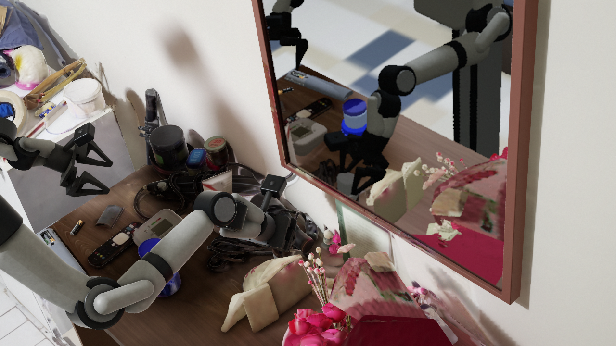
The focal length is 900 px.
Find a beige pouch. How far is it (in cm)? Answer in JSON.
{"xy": [248, 302], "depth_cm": 178.6}
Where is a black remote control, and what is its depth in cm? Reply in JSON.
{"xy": [95, 257], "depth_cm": 204.5}
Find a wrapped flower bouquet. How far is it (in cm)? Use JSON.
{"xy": [395, 320], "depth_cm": 153.6}
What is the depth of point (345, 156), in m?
1.726
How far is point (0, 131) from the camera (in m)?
1.874
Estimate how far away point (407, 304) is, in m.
1.584
